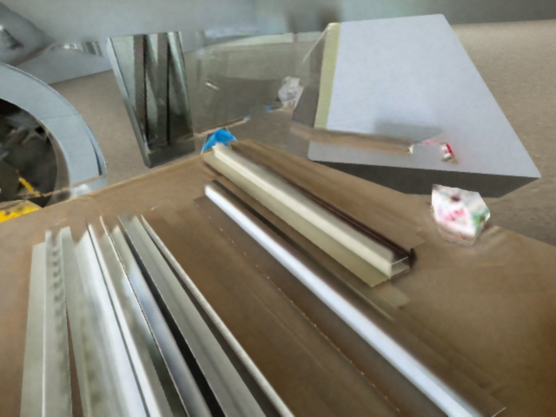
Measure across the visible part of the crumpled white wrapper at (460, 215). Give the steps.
Actual size ≈ 5.9 cm
Endpoints: (431, 209), (486, 221)
Size in the image = √((486 − 431)² + (221 − 209)²) = 56 px
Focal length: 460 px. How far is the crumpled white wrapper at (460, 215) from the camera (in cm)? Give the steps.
Depth = focal length × actual size / size in the image = 460 × 5.9 / 56 = 48.5 cm
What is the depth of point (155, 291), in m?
0.439
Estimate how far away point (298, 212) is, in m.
0.578
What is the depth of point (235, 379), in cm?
31.8
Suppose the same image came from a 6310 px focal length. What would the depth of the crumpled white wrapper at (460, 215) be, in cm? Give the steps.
Depth = focal length × actual size / size in the image = 6310 × 5.9 / 56 = 664.8 cm
